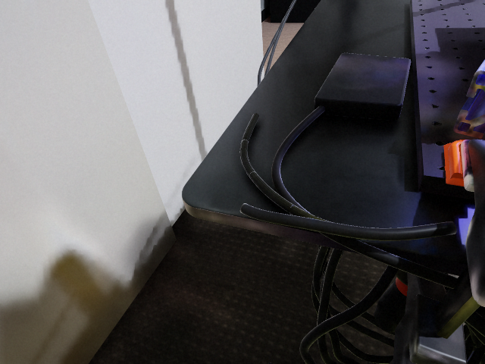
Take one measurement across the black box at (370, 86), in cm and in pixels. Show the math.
True size ≈ 6.6 cm
Edges: (323, 82), (405, 90)
Size in pixels = √((405 − 323)² + (90 − 82)²) = 82 px
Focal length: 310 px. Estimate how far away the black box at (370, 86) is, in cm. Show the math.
Depth = focal length × true size / size in pixels = 310 × 6.6 / 82 = 25.0 cm
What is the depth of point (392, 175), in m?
0.200
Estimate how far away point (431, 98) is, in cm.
24.3
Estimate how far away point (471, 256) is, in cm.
13.4
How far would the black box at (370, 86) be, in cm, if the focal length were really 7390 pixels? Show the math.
Depth = focal length × true size / size in pixels = 7390 × 6.6 / 82 = 594.8 cm
